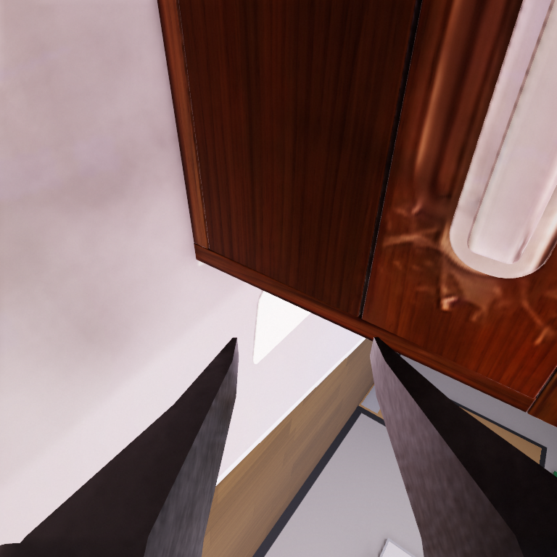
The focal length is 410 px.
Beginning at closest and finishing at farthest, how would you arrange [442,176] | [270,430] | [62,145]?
[442,176]
[62,145]
[270,430]

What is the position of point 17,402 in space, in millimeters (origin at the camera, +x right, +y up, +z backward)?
(-125, -60, -199)

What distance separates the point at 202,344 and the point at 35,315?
14.2cm

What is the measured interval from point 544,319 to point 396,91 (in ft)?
0.33

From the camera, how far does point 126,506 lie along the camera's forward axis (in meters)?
0.08

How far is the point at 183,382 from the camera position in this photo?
1.034 ft

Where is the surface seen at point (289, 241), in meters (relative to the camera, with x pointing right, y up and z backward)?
(0.006, 0.019, -0.212)

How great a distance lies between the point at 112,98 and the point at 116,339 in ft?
0.42

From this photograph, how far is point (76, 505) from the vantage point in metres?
0.08

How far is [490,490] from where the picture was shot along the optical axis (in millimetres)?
81

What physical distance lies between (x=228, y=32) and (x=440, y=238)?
119 mm

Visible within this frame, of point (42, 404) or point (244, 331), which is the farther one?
point (244, 331)

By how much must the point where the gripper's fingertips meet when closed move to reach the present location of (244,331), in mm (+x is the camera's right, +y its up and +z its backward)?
(-40, -24, -221)

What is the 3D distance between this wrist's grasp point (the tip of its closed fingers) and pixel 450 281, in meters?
0.07

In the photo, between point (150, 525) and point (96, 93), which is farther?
point (96, 93)

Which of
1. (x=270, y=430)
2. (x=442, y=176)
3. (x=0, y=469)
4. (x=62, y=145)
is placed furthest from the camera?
(x=270, y=430)

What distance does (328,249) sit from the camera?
0.652 ft

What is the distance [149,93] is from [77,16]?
4.3 centimetres

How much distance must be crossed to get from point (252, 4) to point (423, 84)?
0.07 m

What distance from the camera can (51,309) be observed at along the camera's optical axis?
0.20 m

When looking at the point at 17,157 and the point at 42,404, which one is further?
the point at 42,404

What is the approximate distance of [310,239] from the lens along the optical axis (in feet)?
0.66

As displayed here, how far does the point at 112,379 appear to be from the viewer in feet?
0.81

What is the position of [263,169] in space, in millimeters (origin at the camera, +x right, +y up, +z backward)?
(-7, 52, -196)

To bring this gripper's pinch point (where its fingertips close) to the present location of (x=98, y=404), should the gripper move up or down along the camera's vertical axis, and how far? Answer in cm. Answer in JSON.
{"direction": "down", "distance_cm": 5.2}

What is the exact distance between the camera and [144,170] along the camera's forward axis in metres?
0.21

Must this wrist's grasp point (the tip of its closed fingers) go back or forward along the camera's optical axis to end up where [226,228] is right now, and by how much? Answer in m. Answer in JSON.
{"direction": "forward", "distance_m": 0.091}
